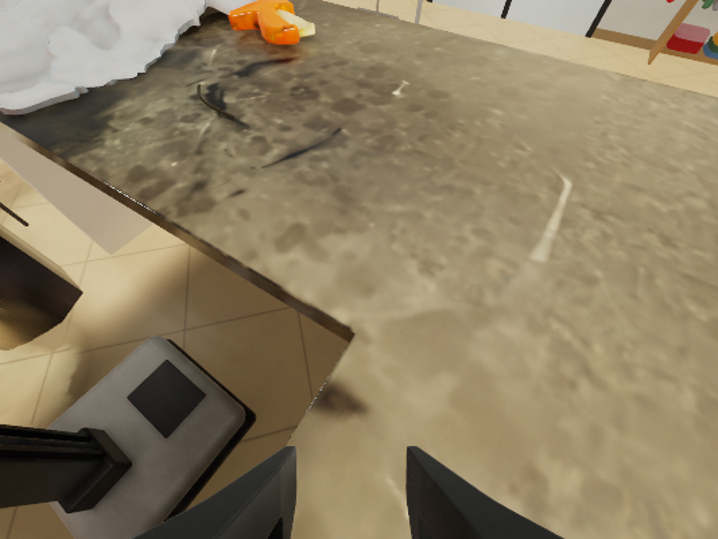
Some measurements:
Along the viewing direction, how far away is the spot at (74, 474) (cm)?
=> I'd say 70.6 cm.
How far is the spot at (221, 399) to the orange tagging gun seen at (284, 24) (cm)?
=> approx 98.7 cm
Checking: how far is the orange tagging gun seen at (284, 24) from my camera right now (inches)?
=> The depth is 16.8 in.
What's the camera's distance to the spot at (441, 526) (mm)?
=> Its depth is about 48 mm.
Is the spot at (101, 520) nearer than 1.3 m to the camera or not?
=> yes
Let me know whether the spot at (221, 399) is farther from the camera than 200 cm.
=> no
